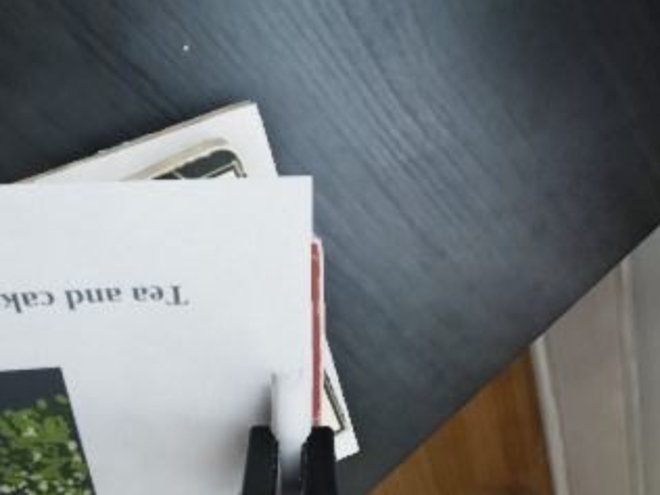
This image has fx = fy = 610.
Roughly how far is the spot at pixel 40,136 from the spot at pixel 13,90 in the actual scene? [inches] Digits only.
0.5
Estimate depth: the spot at pixel 40,136. [inches] Digits only.
6.9
How much distance lies between the spot at pixel 174,399 and the spot at pixel 406,170, point to point? [inches] Digits only.
4.5
distance camera the spot at pixel 554,26
[inches] Digits only.
8.5
I'm trying to figure out if the spot at pixel 293,491 or the spot at pixel 406,170 is closer to the camera. Which?
spot at pixel 293,491
Between the spot at pixel 596,136 and the spot at pixel 13,90, which is further from where the shot was taken?
spot at pixel 596,136
What's the range from the camera to the spot at pixel 174,399? [inches] Digits only.
5.4
Using depth, how far is the spot at pixel 554,26 from the spot at pixel 596,136? [inches] Digits only.
1.7
